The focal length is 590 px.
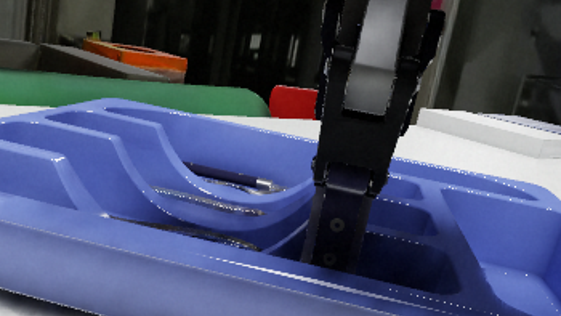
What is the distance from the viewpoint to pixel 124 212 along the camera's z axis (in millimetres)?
338

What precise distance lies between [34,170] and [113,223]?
0.290ft

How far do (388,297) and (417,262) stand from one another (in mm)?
67

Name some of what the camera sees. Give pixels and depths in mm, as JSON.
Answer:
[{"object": "white book", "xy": [494, 137], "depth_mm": 1037}]

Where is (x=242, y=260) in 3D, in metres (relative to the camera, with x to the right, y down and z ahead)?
(-0.013, 0.034, 0.196)

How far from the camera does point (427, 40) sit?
0.198 m

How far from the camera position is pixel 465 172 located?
44.2cm

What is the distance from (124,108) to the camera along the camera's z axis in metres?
0.445

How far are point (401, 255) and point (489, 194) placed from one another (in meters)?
0.151

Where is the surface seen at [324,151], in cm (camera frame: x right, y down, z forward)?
(1.4, -0.2, 19.0)

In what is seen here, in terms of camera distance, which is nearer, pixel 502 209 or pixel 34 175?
pixel 34 175

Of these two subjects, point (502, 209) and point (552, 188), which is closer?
point (502, 209)

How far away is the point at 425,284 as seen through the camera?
0.816 feet

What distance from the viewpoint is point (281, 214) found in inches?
13.14

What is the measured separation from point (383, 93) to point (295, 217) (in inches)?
6.63

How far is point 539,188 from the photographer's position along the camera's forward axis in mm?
430

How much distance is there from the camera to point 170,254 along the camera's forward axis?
0.196 m

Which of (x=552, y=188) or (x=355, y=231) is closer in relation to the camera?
(x=355, y=231)
